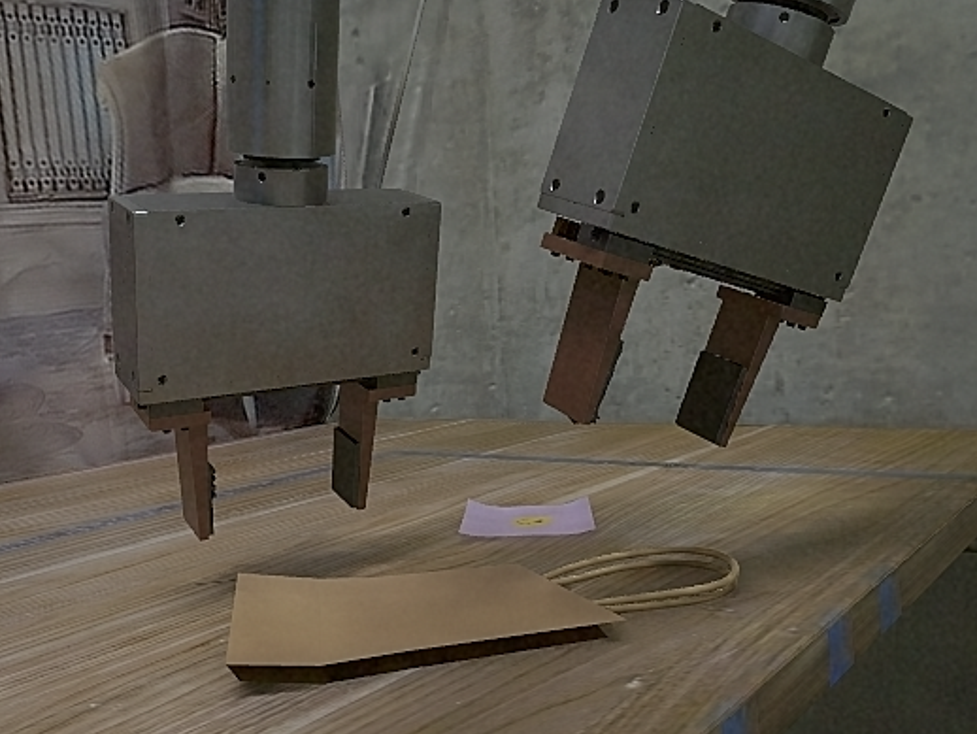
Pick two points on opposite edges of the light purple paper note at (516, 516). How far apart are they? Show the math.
Actual size ≈ 7.6 cm
Endpoints: (464, 517), (591, 515)
Size in pixels = √((591 − 464)² + (517 − 515)²) = 127 px
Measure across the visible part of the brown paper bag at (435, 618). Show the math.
Actual size ≈ 19.6 cm
Endpoints: (230, 632), (710, 601)
Size in pixels = √((710 − 230)² + (632 − 601)²) = 481 px
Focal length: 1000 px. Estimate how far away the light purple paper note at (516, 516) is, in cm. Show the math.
Distance from the camera = focal length × actual size ÷ size in pixels = 1000 × 7.6 ÷ 127 = 59.8 cm
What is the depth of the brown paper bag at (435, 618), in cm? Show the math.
Distance from the camera = focal length × actual size ÷ size in pixels = 1000 × 19.6 ÷ 481 = 40.7 cm
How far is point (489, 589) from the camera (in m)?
0.439
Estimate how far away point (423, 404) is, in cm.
123.7
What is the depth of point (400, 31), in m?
1.217
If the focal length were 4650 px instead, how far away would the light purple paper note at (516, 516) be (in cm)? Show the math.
Distance from the camera = focal length × actual size ÷ size in pixels = 4650 × 7.6 ÷ 127 = 278.3 cm
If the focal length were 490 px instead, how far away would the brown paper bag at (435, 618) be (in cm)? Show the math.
Distance from the camera = focal length × actual size ÷ size in pixels = 490 × 19.6 ÷ 481 = 20.0 cm
